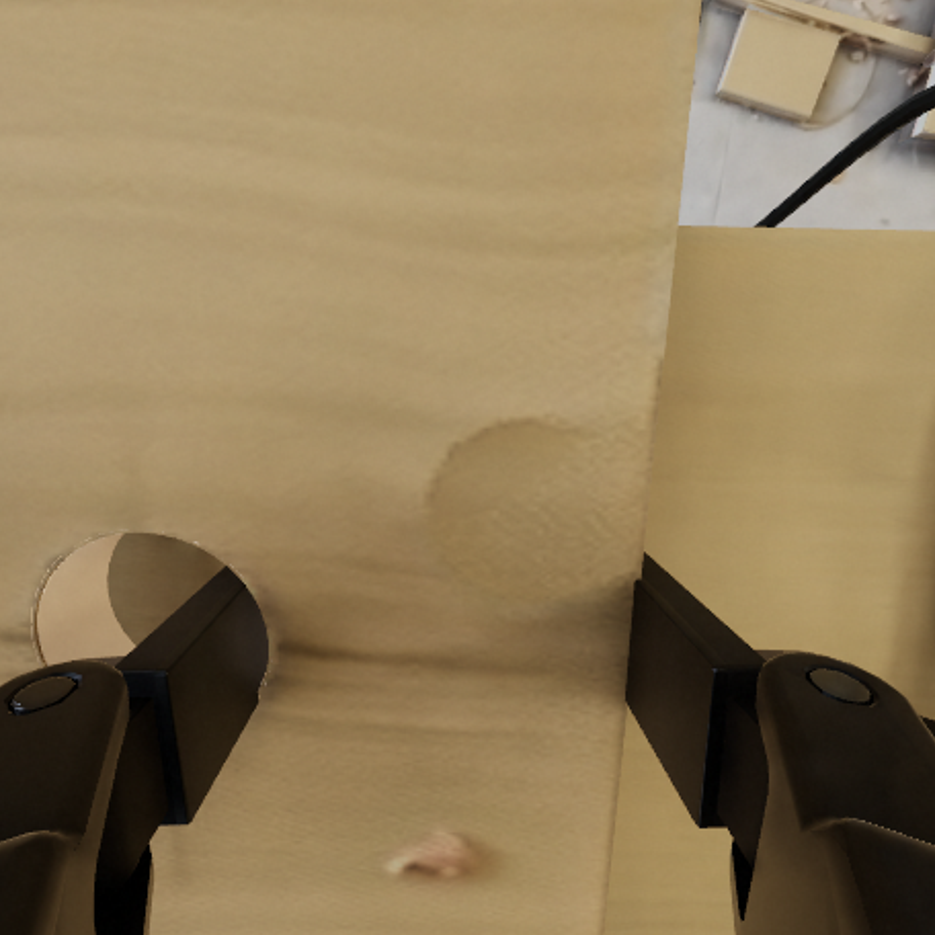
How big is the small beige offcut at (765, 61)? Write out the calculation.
Physical size ≈ 16.3 cm
Edge pixels: (730, 50), (824, 80)
Size in pixels = √((824 - 730)² + (80 - 50)²) = 99 px
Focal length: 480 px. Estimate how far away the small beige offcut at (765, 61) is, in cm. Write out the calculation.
Depth = focal length × physical size / size in pixels = 480 × 16.3 / 99 = 79.0 cm
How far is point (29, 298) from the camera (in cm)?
6.7
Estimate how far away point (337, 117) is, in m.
0.062
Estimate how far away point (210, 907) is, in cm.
9.0
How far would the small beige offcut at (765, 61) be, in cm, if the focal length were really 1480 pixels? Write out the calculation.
Depth = focal length × physical size / size in pixels = 1480 × 16.3 / 99 = 243.7 cm
